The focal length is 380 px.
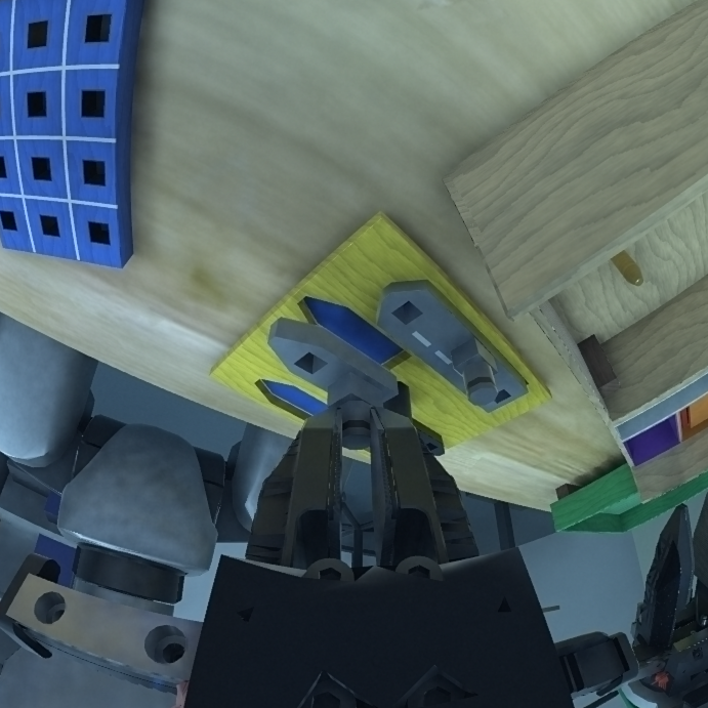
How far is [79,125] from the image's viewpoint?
7.4 cm

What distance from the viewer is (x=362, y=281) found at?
12.1 cm

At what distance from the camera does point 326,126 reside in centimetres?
9.2

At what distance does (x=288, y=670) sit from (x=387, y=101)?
11.4 cm

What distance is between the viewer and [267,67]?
3.09 inches

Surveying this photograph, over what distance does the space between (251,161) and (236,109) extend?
17mm

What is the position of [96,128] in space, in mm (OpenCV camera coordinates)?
(-71, -63, 76)

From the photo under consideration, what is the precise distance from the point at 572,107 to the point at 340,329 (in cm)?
10.8

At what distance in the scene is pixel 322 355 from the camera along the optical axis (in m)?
0.113

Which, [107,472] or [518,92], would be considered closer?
[518,92]

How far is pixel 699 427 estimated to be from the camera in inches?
5.55

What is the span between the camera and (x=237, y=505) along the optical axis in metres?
0.292

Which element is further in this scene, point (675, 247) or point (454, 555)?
point (675, 247)

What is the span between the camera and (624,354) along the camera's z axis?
5.37 inches

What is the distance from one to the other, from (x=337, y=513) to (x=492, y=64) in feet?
0.375

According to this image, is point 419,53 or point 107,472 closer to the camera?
point 419,53

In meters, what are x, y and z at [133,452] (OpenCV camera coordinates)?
(-0.169, 0.076, 0.254)
